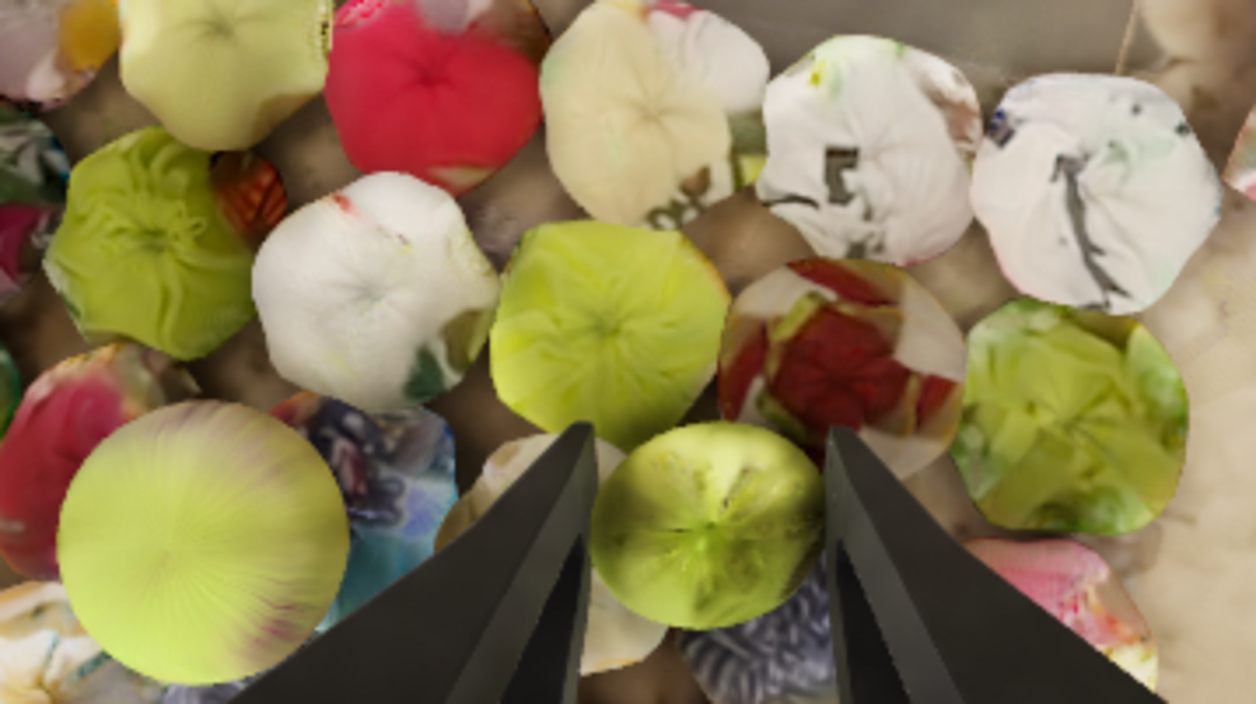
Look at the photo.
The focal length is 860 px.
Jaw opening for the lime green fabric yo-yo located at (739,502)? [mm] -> Measured across, the lime green fabric yo-yo located at (739,502) comes to 30 millimetres.
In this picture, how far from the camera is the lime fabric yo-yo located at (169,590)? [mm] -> Relative to the camera, the lime fabric yo-yo located at (169,590) sits at a depth of 103 millimetres.
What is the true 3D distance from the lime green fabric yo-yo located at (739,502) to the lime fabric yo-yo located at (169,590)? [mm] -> distance from the lime green fabric yo-yo located at (739,502) to the lime fabric yo-yo located at (169,590) is roughly 69 millimetres
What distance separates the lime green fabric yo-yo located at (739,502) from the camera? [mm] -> By my estimate, the lime green fabric yo-yo located at (739,502) is 109 millimetres from the camera.
